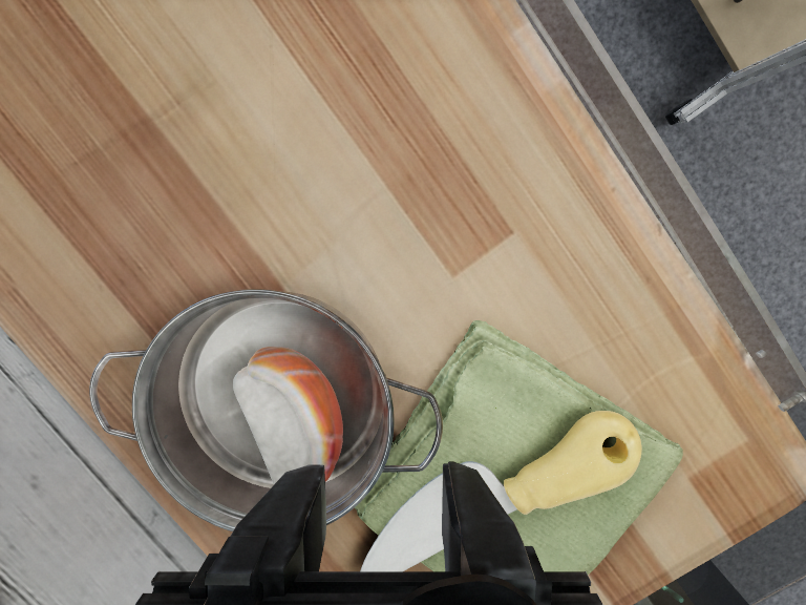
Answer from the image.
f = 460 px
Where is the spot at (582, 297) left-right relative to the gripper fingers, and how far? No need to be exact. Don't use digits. right eight centimetres
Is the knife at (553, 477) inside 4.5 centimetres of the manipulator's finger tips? no
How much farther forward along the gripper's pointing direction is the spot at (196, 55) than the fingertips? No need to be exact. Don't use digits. six centimetres
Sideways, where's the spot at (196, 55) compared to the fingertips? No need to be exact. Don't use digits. left seven centimetres
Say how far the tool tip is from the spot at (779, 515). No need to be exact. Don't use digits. nineteen centimetres
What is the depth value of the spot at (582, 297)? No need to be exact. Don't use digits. nineteen centimetres
